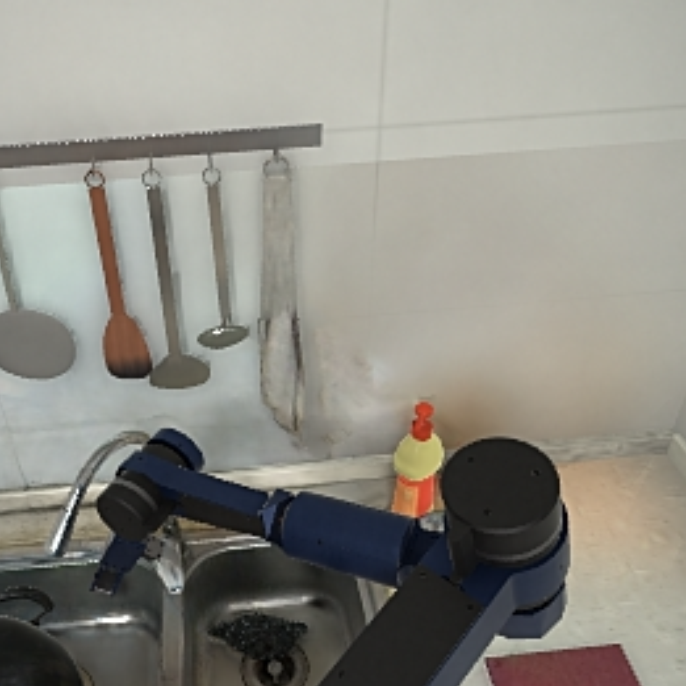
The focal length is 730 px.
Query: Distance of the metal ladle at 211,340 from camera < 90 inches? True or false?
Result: true
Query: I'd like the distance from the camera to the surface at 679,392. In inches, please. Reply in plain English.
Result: That's 54.4 inches.
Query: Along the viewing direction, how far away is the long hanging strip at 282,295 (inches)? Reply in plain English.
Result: The long hanging strip at 282,295 sits about 42.6 inches away.
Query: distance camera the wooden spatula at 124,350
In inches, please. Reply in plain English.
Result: Roughly 42.7 inches.
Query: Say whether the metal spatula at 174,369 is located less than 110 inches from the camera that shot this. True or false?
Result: true
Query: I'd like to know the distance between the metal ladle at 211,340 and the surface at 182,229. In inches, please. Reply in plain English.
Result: Roughly 6.7 inches.
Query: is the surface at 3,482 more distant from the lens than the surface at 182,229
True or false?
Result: true
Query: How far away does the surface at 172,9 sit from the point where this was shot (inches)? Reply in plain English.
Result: Roughly 33.4 inches from the viewpoint.
